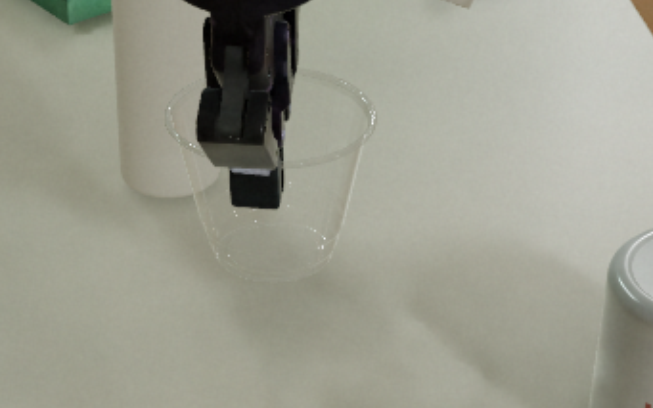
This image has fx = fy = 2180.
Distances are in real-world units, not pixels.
Q: distance between the spot at (270, 165) and the spot at (424, 161)? -> 0.251 metres
What is the depth value of the spot at (562, 18)? -> 1.308 metres
The spot at (270, 165) and the spot at (25, 182): how much farther off is the second one? -> 0.219 metres
the depth at the spot at (542, 60)? -> 1.261 metres
